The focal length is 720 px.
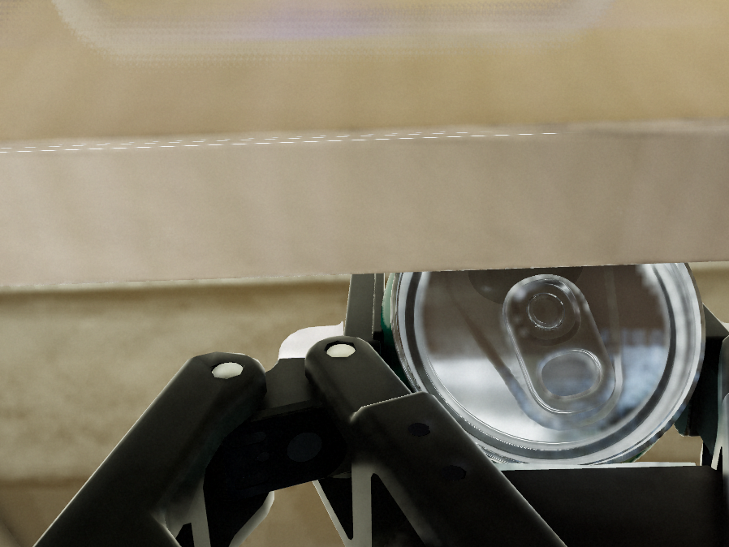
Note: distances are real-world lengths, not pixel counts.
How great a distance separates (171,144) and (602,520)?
66 millimetres

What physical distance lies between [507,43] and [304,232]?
1.27 inches

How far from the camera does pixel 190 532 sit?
0.10m

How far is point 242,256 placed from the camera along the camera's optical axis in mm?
80

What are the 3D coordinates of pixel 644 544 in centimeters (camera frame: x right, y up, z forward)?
(3.2, -3.1, 8.5)

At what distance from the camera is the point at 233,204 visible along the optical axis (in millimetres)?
75

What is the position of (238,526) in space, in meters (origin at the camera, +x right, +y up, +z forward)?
(-0.020, -0.040, 0.117)

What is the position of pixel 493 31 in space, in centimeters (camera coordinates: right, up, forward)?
(1.5, 2.9, 8.5)

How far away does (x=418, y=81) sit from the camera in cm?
7.6

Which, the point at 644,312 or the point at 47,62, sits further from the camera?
the point at 644,312

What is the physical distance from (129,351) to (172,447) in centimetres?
18.6

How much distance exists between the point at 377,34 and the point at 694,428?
97 millimetres

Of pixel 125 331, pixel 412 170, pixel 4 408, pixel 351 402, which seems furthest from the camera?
pixel 4 408

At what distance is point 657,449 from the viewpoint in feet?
1.05

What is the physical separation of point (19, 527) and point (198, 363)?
299mm

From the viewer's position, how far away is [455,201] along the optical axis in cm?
7.5

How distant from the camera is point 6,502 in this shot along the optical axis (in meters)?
0.34

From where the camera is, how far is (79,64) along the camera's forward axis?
0.08 m

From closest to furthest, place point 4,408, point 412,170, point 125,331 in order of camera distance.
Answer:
point 412,170
point 125,331
point 4,408

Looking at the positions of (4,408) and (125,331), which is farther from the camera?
(4,408)

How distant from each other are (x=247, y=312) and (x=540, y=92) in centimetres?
19.8

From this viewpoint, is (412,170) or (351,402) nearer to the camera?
(412,170)

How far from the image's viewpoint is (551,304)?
0.12 m
